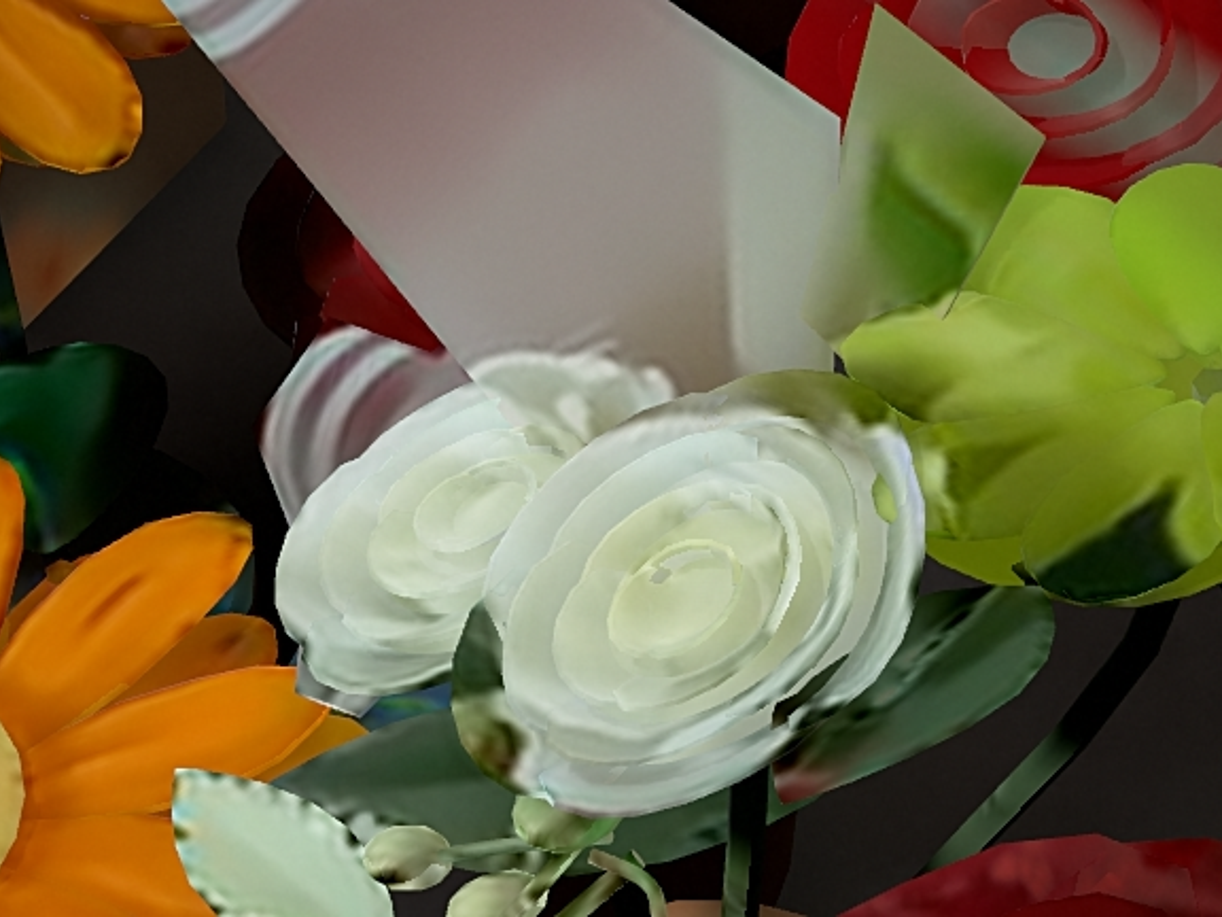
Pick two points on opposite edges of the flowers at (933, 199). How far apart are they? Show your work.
Actual span ≈ 1.7 cm
Opposite edges: (840, 176), (1001, 216)
Span in the image = sqrt((1001 - 840)^2 + (216 - 176)^2) = 166 px
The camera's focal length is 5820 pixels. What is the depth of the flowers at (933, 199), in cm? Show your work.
Depth = focal length * actual span / span in the image = 5820 * 1.7 / 166 = 59.6 cm
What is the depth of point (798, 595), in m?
0.540
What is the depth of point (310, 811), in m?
0.576
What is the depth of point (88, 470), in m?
0.634
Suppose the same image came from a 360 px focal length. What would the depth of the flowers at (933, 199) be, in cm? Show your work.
Depth = focal length * actual span / span in the image = 360 * 1.7 / 166 = 3.7 cm
